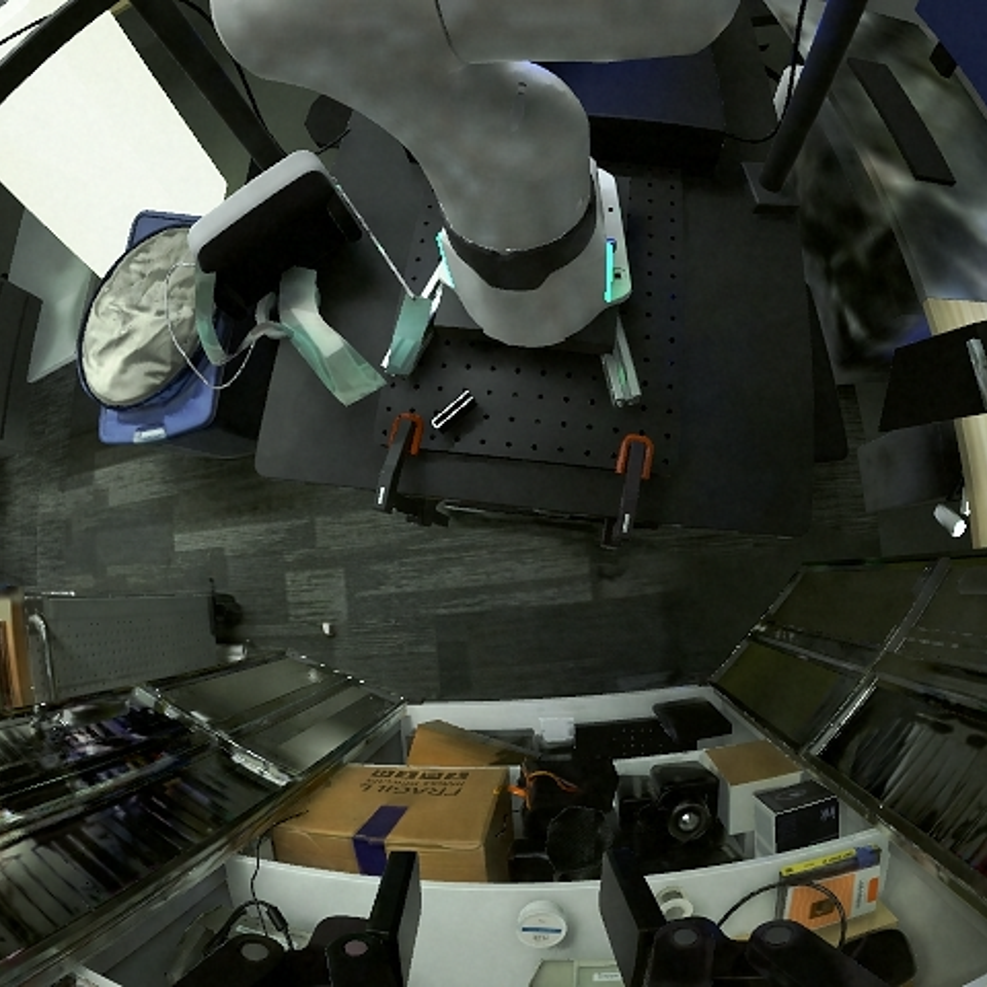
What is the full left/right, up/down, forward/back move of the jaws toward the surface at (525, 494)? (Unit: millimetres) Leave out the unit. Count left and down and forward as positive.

(-29, -132, 397)

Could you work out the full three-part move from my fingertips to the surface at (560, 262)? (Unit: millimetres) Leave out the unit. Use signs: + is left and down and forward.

(-45, -289, 226)

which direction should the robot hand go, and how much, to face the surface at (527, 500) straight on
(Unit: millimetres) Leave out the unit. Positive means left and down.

(-30, -126)

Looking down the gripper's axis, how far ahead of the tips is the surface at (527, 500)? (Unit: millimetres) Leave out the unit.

396

